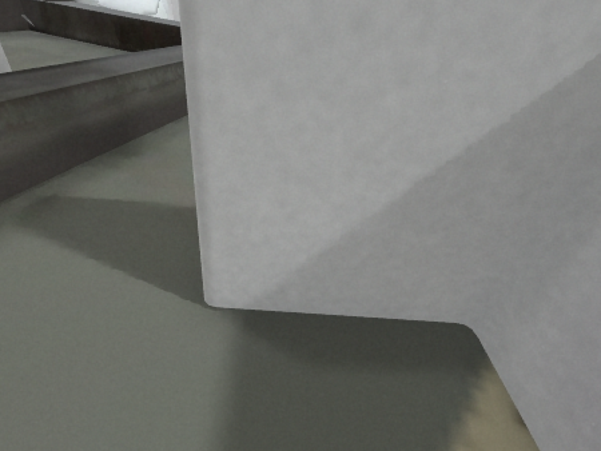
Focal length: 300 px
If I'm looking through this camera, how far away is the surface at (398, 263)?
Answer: That's 69 mm.
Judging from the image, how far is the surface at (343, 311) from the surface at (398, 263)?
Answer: Somewhere around 21 mm.
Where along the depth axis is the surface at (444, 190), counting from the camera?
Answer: The surface at (444, 190) sits about 57 mm away.
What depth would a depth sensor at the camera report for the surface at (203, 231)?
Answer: Roughly 62 mm.
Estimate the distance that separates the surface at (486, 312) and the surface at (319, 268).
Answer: Close to 46 mm.
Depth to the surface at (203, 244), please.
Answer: Looks like 64 mm.
